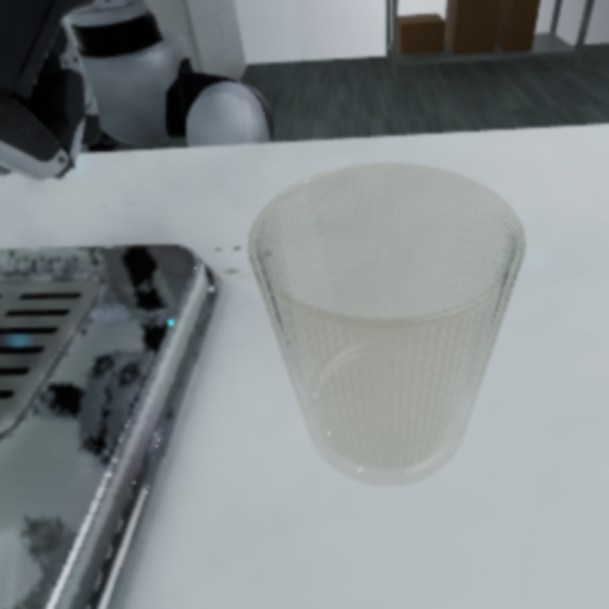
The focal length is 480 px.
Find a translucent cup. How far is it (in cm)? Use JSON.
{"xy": [393, 298], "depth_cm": 22.3}
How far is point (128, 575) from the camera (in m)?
0.170
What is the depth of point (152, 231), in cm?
34.2
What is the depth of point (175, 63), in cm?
55.4
